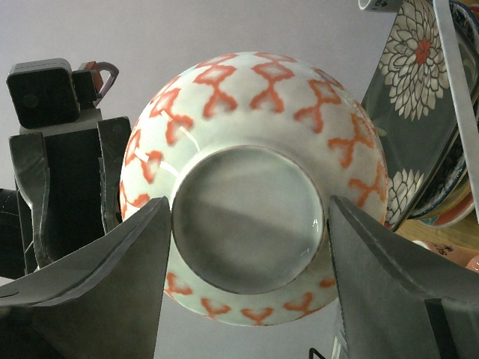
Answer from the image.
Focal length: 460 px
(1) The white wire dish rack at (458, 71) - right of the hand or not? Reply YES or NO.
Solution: YES
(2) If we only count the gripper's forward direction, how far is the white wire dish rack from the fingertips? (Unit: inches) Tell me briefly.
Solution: Something like 5.3 inches.
